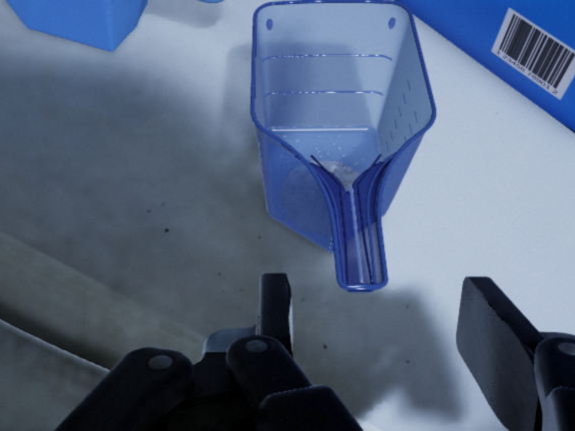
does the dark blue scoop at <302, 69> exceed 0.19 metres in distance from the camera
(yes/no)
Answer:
yes
